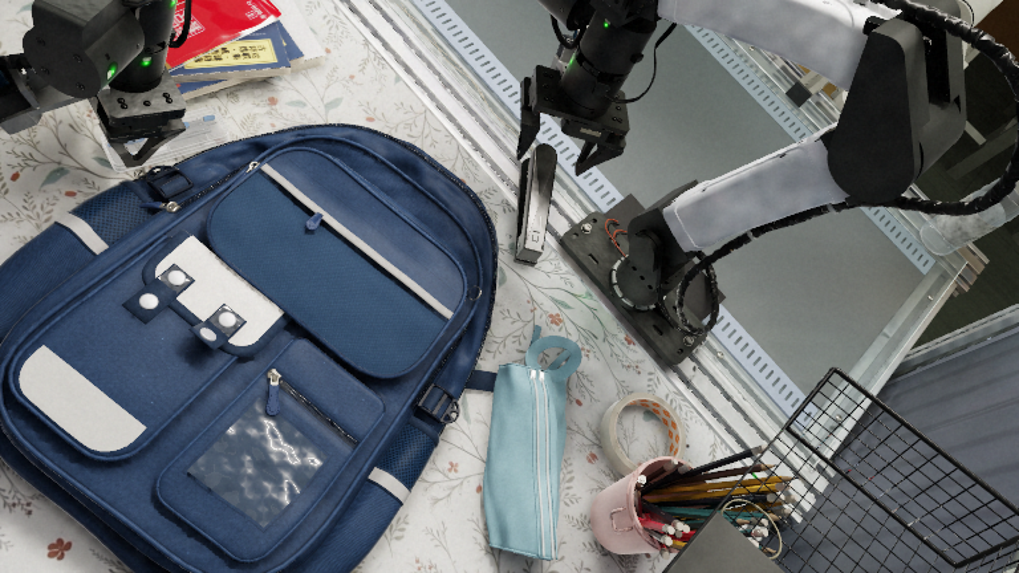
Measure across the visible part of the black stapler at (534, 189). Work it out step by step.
Physical size ≈ 14.6 cm
Edges: (523, 265), (541, 143)
Apparent size = √((541 - 523)² + (265 - 143)²) = 123 px
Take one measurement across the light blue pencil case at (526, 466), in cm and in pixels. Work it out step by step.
Physical size ≈ 21.3 cm
Edges: (516, 553), (541, 338)
Apparent size = √((541 - 516)² + (553 - 338)²) = 216 px
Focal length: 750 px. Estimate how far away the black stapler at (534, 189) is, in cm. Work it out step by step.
Depth = focal length · physical size / apparent size = 750 · 14.6 / 123 = 89.0 cm
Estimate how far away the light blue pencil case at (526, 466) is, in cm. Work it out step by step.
Depth = focal length · physical size / apparent size = 750 · 21.3 / 216 = 74.0 cm
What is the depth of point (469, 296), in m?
0.77
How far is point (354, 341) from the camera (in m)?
0.71
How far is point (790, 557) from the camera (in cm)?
78.3
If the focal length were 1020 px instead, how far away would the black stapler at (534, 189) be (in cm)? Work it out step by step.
Depth = focal length · physical size / apparent size = 1020 · 14.6 / 123 = 121.1 cm
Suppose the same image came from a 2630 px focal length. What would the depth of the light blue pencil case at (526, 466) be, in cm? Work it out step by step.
Depth = focal length · physical size / apparent size = 2630 · 21.3 / 216 = 259.3 cm
